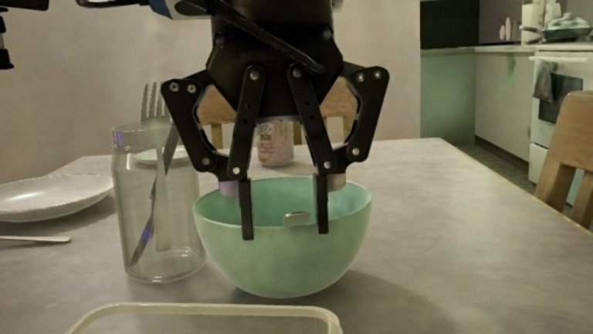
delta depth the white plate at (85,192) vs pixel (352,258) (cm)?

36.3 centimetres

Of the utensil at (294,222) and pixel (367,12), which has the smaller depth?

the utensil at (294,222)

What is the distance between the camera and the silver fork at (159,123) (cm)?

44.0 centimetres

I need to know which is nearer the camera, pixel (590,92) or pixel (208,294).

pixel (208,294)

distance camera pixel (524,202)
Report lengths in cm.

63.2 centimetres

